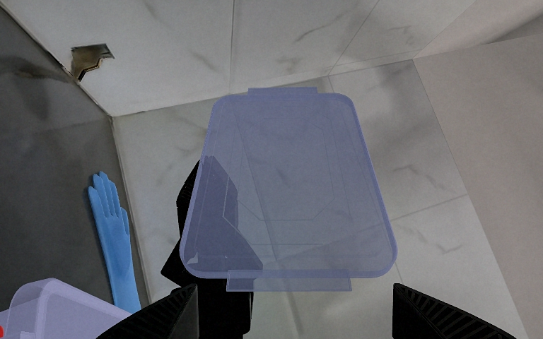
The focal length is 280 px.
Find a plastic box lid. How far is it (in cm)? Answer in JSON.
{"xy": [276, 150], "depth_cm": 24.8}
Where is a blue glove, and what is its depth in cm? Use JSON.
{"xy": [100, 197], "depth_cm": 49.0}
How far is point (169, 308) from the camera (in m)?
0.117
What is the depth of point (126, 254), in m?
0.535
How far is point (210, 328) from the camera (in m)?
0.272
